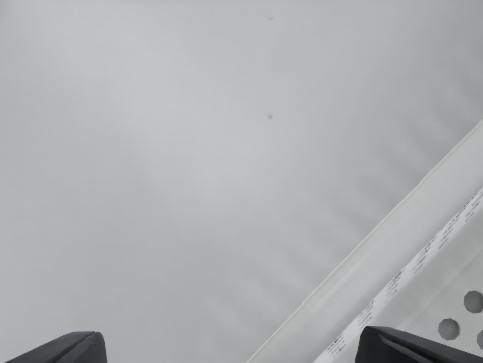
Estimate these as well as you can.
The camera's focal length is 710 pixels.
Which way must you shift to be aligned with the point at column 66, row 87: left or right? left
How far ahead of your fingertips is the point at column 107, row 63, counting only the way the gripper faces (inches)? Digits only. 6
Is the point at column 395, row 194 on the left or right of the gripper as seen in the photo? right
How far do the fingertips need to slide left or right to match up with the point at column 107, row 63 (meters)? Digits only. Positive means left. 0.04
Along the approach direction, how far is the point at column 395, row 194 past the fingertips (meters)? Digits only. 0.11
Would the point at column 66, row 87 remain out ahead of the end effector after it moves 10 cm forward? yes
